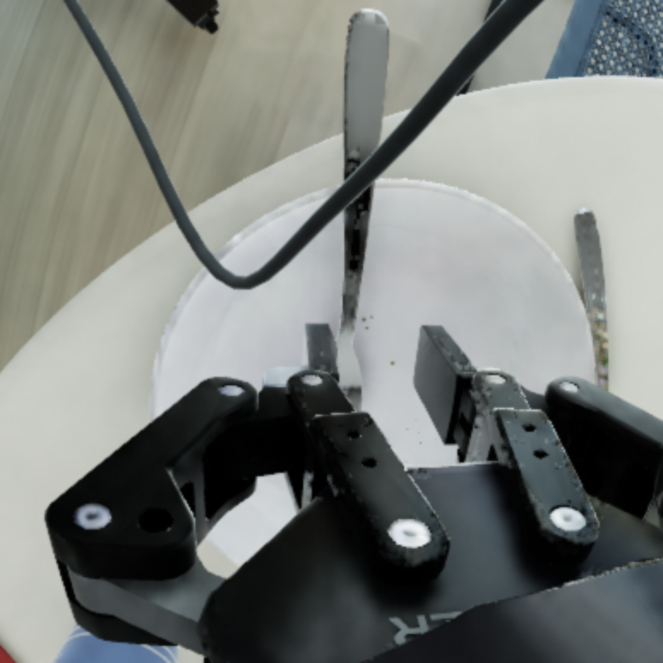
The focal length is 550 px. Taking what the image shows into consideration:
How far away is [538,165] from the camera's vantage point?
23.9cm

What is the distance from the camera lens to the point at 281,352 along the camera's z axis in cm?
23.9

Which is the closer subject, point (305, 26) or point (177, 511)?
point (177, 511)

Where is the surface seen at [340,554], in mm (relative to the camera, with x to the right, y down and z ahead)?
(2, 34, 78)

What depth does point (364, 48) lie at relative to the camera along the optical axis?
6.00 inches

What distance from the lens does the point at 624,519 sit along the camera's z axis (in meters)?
0.086

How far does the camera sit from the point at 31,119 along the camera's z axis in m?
0.874

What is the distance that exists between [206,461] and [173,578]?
0.167ft

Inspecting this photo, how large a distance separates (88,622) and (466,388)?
0.103 metres

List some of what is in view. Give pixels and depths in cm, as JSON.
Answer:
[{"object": "silver spoon", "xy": [586, 233], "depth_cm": 24.8}, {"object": "silver fork", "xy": [360, 137], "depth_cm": 16.8}]

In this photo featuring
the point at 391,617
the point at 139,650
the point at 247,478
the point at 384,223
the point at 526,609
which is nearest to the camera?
the point at 526,609

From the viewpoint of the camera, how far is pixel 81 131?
895 millimetres

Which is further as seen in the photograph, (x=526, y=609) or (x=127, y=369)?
(x=127, y=369)

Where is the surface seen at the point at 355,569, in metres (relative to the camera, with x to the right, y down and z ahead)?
(0.004, 0.035, 0.075)

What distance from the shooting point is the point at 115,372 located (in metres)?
0.242

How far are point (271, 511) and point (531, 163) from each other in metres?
0.200

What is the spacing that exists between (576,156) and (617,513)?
0.203m

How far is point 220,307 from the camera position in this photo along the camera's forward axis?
0.212m
